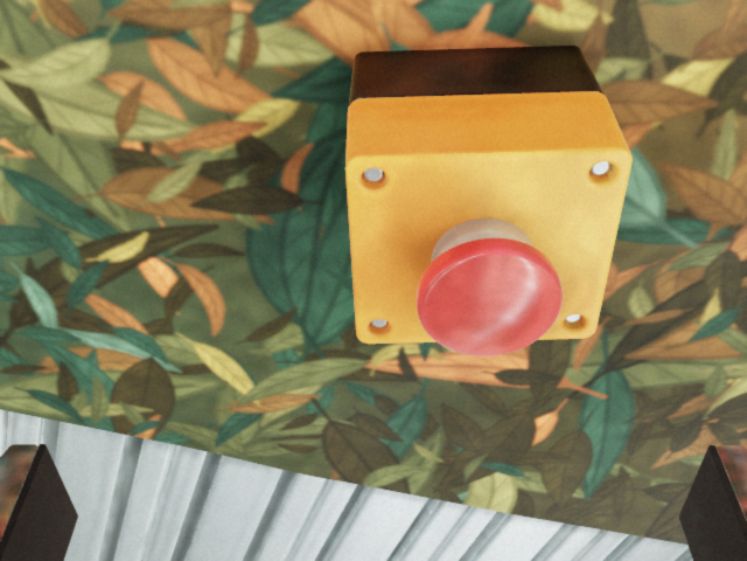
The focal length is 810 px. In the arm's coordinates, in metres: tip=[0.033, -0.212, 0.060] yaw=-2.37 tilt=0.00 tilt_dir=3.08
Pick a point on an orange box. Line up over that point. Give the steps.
Orange box: at (508, 144)
Where the gripper would land: (374, 16)
Error right in the picture: about 0.035 m
Error up in the picture: about -0.009 m
Picture right, in the arm's axes = (cos(yaw), sin(yaw)) = (cos(-2.37), sin(-2.37)) = (-0.717, -0.697)
Picture up, in the arm's axes = (-sin(yaw), cos(yaw)) = (0.697, -0.717)
Move = error right * picture right + error up * picture up = 0.035 * (-0.717, -0.697) + (-0.009) * (0.697, -0.717) = (-0.031, -0.018) m
New position = tip + move = (0.033, -0.212) + (-0.031, -0.018) = (0.002, -0.230) m
Distance to move = sqrt((-0.031)^2 + (-0.018)^2) = 0.036 m
Lined up before moving (within 0.02 m)? 0.036 >= 0.02, so no
